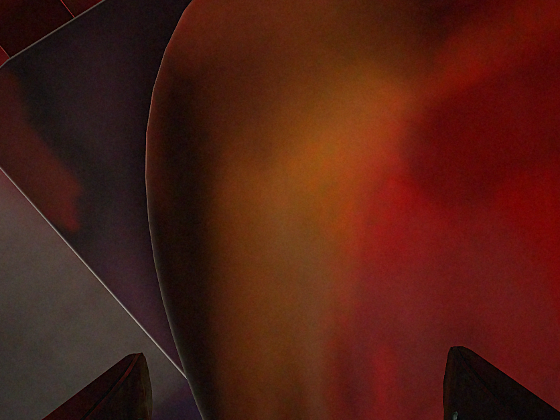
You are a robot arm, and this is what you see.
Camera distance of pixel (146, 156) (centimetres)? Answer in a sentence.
From where the picture was taken, pixel (146, 156) is about 16 centimetres away.
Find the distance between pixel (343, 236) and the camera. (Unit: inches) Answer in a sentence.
Pixel (343, 236) lies at roughly 6 inches from the camera.
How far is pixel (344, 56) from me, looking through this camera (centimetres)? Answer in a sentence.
The camera is separated from pixel (344, 56) by 15 centimetres.
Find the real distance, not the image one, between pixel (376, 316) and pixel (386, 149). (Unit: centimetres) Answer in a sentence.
Between pixel (376, 316) and pixel (386, 149), the distance is 6 centimetres.
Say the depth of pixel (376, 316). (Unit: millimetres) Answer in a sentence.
Pixel (376, 316) lies at roughly 172 millimetres from the camera.
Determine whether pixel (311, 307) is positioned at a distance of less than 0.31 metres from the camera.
Yes.
